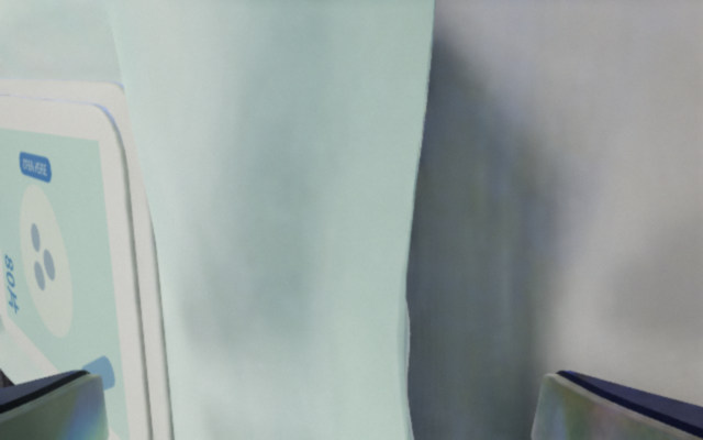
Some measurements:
How far is the surface at [179, 398] from the surface at [132, 150]?
A. 8.6 cm
B. 3.9 cm
C. 12.6 cm
D. 5.8 cm
Answer: B.
How far is the surface at [216, 146] from where the picture was taken?
A. 9.7 cm
B. 6.3 cm
C. 4.0 cm
Answer: B.
So how far away from us is the surface at [346, 345] in this picture?
A. 10.0 cm
B. 6.6 cm
C. 15.2 cm
D. 23.0 cm
Answer: B.
In this picture, how far from the camera is the surface at [179, 398]?
A. 8.4 cm
B. 16.0 cm
Answer: A.
